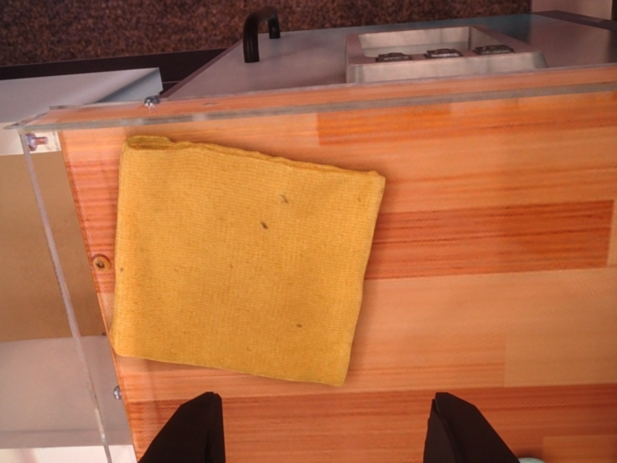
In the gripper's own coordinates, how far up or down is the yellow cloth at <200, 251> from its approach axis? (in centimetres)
1.4 up
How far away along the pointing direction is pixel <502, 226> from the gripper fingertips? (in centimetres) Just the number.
9.4
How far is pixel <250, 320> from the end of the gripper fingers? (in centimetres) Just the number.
9.8
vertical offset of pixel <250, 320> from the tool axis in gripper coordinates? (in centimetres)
1.8 down
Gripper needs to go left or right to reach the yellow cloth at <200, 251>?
left
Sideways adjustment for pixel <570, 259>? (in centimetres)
10.5 to the right
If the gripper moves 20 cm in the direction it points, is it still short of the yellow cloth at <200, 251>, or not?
Nope.
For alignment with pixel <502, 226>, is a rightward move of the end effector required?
Yep.
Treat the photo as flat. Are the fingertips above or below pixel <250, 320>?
Below.
